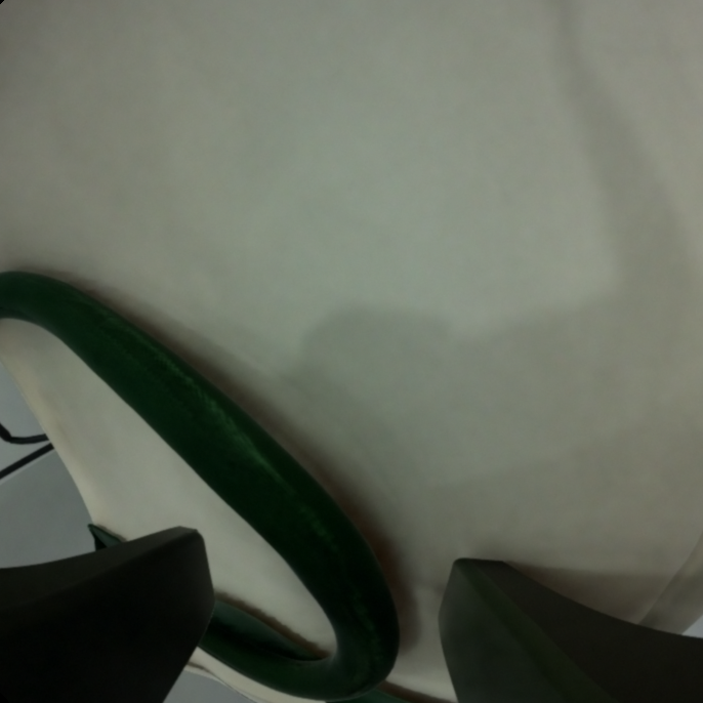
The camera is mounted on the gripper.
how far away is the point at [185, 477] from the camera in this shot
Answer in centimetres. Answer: 8.4
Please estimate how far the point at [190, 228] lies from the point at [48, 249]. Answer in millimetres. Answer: 53
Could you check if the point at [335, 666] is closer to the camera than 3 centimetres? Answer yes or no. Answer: No
